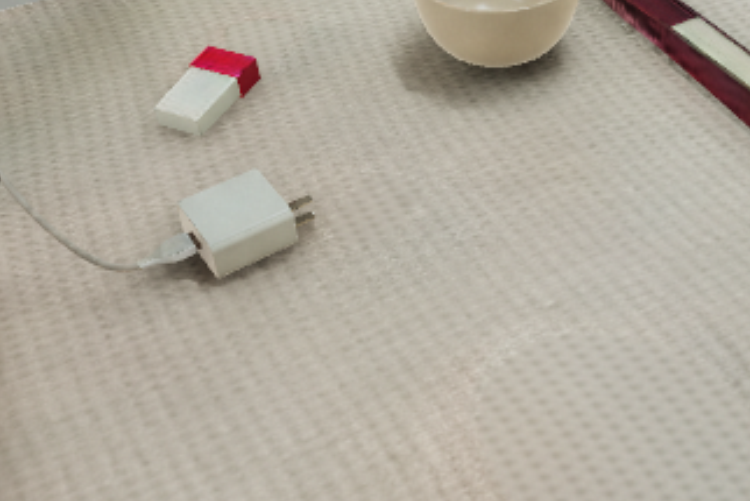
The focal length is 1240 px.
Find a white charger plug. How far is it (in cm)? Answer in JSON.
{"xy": [248, 222], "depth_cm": 69.0}
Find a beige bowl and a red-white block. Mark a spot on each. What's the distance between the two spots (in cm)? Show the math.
Beige bowl: pixel (469, 12), depth ≈ 77.3 cm
Red-white block: pixel (203, 103), depth ≈ 79.1 cm
Offset across the image ≈ 17.9 cm
Depth offset = 79.1 - 77.3 = 1.8 cm
Straight-line distance = √(offset across the image² + depth offset²) = √(17.9² + 1.8²) = 18.0 cm
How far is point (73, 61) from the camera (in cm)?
85.6
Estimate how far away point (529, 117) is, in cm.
79.5
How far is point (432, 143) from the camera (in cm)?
77.9
